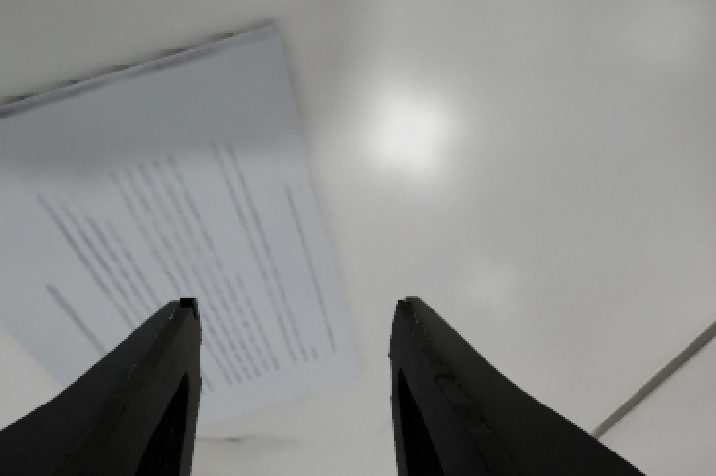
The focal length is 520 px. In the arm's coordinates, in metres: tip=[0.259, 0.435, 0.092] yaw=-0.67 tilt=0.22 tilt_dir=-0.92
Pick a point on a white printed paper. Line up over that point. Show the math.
White printed paper: at (138, 145)
Where the gripper would land: (234, 93)
Offset right in the image ≈ -0.036 m
Offset up in the image ≈ -0.016 m
Image right, in the arm's axes = (cos(yaw), sin(yaw)) = (cos(-0.67), sin(-0.67)) = (0.784, -0.621)
Image up, in the arm's axes = (-sin(yaw), cos(yaw)) = (0.621, 0.784)
Move = offset right * image right + offset up * image up = -0.036 * (0.784, -0.621) + (-0.016) * (0.621, 0.784) = (-0.038, 0.010) m
Goal = tip + move = (0.259, 0.435) + (-0.038, 0.010) = (0.221, 0.445) m
Distance to move = sqrt((-0.038)^2 + 0.010^2) = 0.039 m
Lined up before moving (within 0.02 m)? 0.039 >= 0.02, so no
